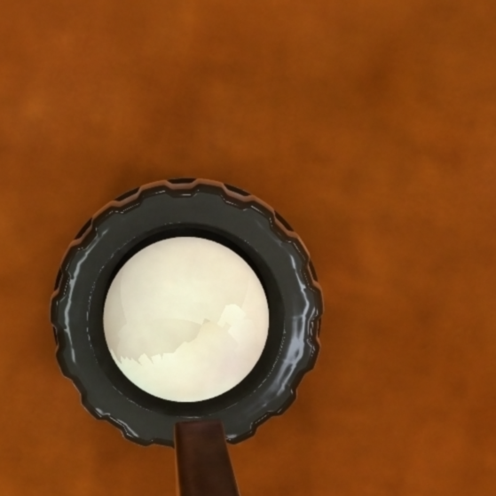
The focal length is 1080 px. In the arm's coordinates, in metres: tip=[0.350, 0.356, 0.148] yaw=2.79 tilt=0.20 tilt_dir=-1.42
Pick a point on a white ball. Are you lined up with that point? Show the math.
White ball: at (206, 294)
Spot straight below the gripper: (312, 352)
Error right in the picture ≈ -0.025 m
Error up in the picture ≈ 0.025 m
Picture right, in the arm's axes = (cos(yaw), sin(yaw)) = (cos(2.79), sin(2.79)) = (-0.939, 0.344)
Picture up, in the arm's axes = (-sin(yaw), cos(yaw)) = (-0.344, -0.939)
Move = error right × picture right + error up × picture up = -0.025 × (-0.939, 0.344) + 0.025 × (-0.344, -0.939) = (0.015, -0.032) m
New position = tip + move = (0.350, 0.356) + (0.015, -0.032) = (0.365, 0.324) m
Distance to move = √(0.015² + (-0.032)²) = 0.035 m
Lined up (within 0.02 m)? 0.035 ≥ 0.02, so no
